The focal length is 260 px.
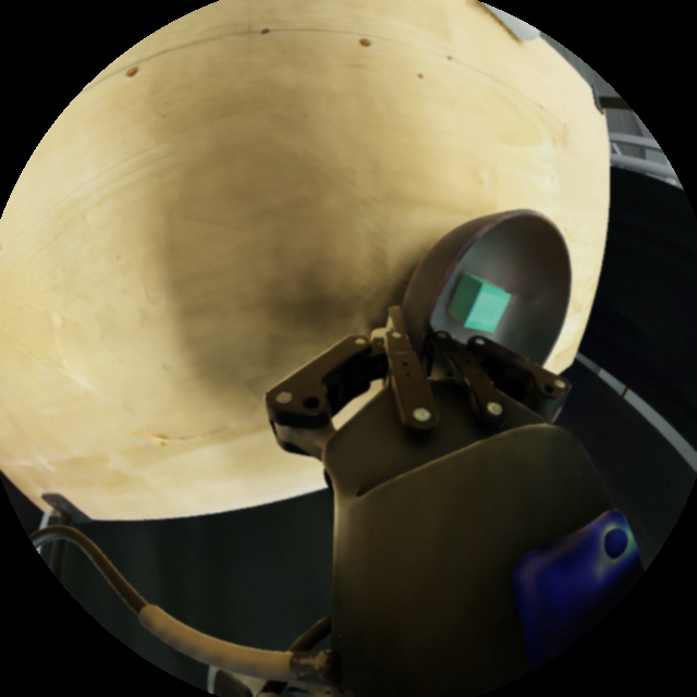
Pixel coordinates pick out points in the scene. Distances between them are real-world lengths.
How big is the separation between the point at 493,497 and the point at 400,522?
0.052 ft

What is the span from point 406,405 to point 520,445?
41 millimetres

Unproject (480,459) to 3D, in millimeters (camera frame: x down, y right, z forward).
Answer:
(19, 22, 37)

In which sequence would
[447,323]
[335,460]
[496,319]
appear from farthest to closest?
[447,323] > [496,319] > [335,460]

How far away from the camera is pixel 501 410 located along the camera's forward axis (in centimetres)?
7.1

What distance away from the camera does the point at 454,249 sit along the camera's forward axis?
0.370 ft

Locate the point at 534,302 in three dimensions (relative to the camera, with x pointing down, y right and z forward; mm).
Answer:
(-43, 173, 193)

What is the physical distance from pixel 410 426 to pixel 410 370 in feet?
0.084

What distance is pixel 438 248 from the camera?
13.1 cm

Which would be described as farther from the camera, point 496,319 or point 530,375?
point 496,319

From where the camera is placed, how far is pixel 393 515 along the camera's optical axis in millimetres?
37

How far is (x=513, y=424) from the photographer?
0.074 metres

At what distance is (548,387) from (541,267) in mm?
144

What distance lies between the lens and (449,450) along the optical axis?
0.065 meters

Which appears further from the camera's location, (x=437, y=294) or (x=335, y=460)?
(x=437, y=294)

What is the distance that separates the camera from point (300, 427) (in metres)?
0.083

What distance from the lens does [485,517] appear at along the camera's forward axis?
28mm
